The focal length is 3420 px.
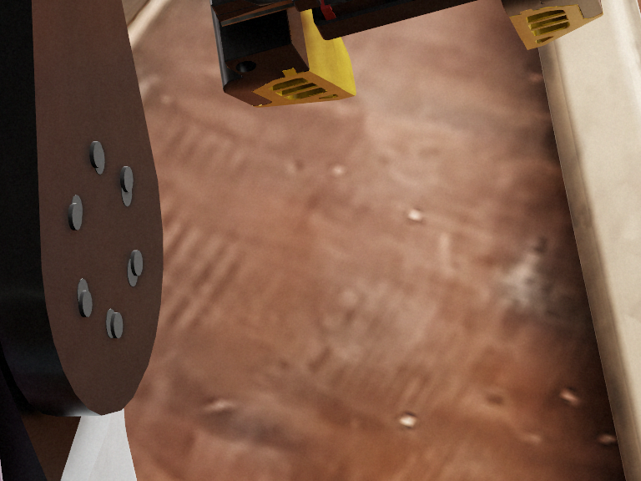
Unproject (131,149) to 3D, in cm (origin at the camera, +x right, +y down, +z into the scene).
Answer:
(-3.5, -1.7, 63.6)

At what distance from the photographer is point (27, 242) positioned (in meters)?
0.59

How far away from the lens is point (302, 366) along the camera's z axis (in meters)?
1.05

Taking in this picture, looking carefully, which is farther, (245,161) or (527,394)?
(245,161)

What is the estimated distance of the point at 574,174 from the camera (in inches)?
40.61

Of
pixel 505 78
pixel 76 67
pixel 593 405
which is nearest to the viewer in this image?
pixel 76 67

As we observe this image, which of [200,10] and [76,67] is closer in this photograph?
[76,67]

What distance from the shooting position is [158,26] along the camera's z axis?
113.1 centimetres

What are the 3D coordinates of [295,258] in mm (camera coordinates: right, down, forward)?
(-8, 6, 1070)

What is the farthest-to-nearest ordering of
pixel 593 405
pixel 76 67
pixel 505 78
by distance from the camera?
pixel 505 78 → pixel 593 405 → pixel 76 67

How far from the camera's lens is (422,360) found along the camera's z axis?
1.04m

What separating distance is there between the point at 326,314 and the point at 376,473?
0.06m

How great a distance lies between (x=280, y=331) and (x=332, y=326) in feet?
0.06

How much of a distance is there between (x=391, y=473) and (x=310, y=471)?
0.03m

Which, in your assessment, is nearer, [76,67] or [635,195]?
[76,67]

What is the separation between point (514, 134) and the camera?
107.1 cm

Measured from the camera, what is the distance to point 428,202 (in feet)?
3.50

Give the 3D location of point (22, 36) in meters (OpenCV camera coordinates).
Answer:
(-0.051, -0.035, 0.591)

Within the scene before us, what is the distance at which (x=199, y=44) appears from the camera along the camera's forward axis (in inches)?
44.20

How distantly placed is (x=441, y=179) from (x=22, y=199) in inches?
19.14

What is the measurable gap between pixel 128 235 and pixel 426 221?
1.429 feet

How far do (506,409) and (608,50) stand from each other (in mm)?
117

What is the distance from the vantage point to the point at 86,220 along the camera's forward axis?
0.61 meters
